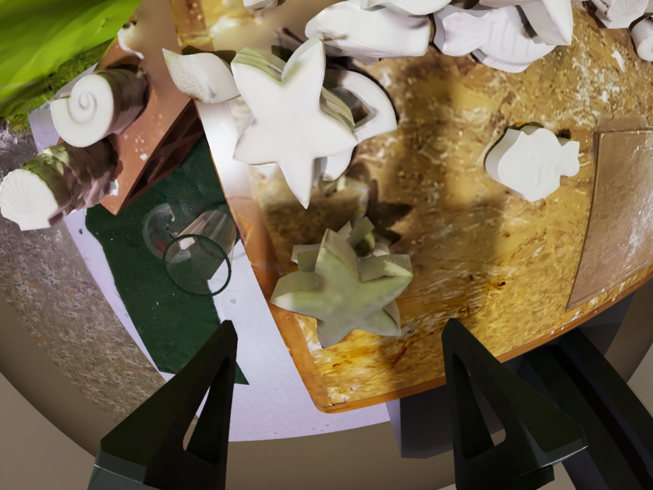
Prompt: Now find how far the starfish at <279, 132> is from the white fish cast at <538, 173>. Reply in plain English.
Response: Approximately 16.3 cm.

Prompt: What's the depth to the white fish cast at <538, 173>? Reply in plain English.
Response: 15.7 cm from the camera.

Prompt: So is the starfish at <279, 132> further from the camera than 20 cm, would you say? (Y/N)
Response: N

